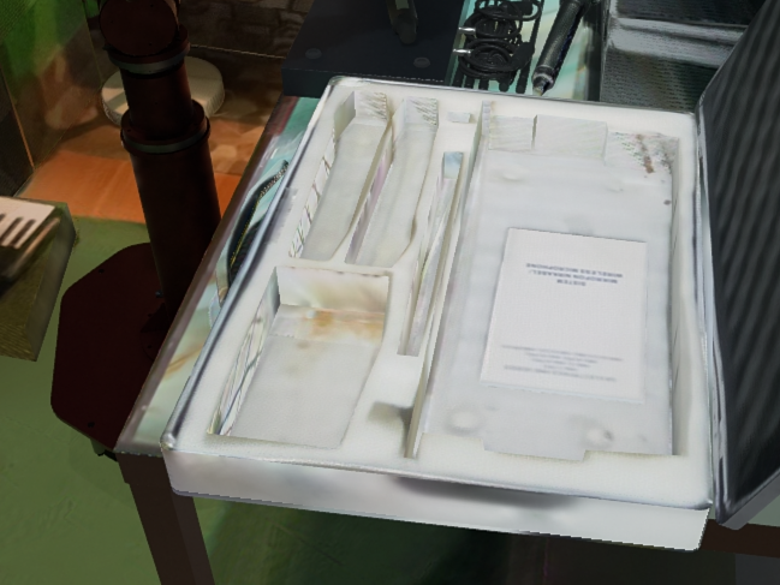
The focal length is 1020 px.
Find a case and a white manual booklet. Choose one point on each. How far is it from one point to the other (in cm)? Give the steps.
Case: pixel (394, 315), depth ~ 98.6 cm
White manual booklet: pixel (561, 329), depth ~ 104.8 cm
Gap in the image plane ~ 16.9 cm
Depth gap = 104.8 - 98.6 = 6.2 cm
Straight-line distance = sqrt(gap in the image plane**2 + depth gap**2) = sqrt(16.9**2 + 6.2**2) = 18.0 cm
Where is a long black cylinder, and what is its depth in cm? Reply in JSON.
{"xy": [552, 61], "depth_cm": 142.5}
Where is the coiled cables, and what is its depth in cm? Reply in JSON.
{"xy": [519, 7], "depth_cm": 155.6}
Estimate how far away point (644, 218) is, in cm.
119.4
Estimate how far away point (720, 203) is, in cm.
109.3
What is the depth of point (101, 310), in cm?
202.0
